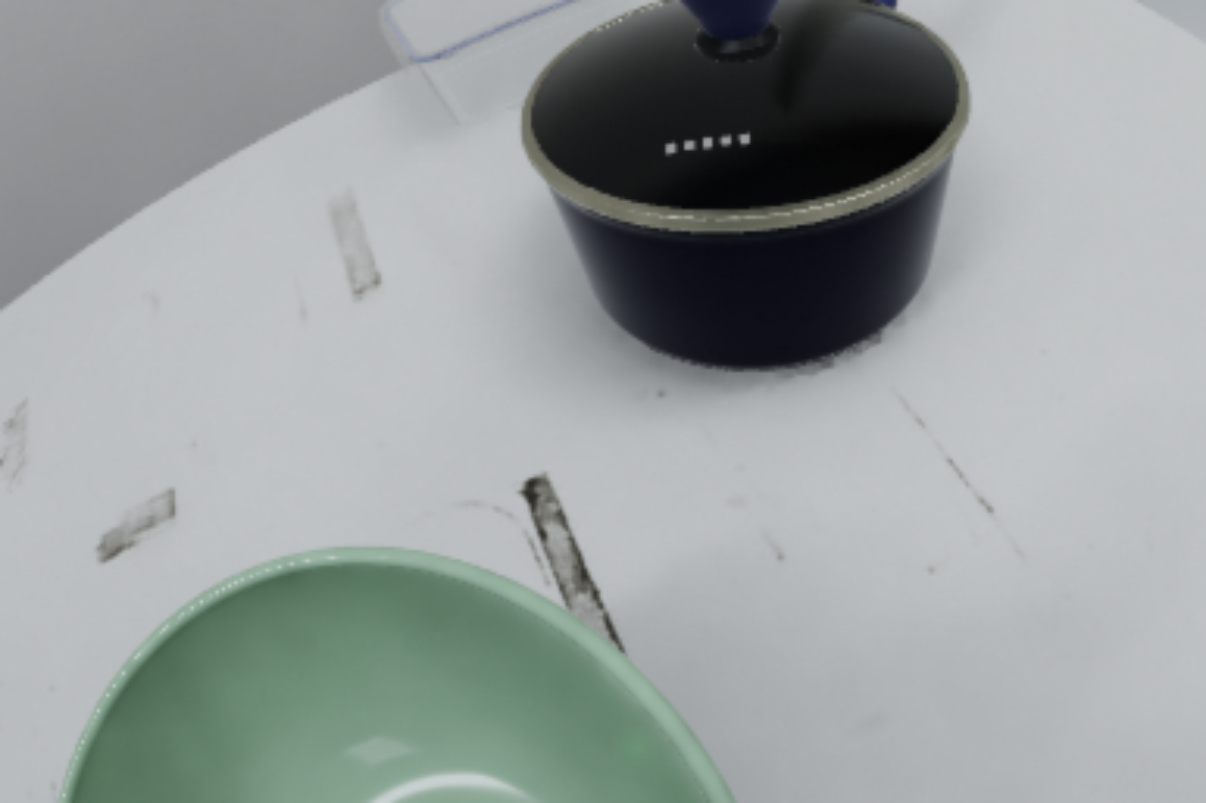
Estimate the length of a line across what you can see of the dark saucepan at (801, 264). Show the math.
Actual size ≈ 13.2 cm
Opposite edges: (588, 284), (934, 252)
Size in pixels = √((934 - 588)² + (284 - 252)²) = 347 px
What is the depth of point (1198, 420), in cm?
24.9
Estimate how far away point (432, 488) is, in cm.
27.7
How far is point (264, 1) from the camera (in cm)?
73.9
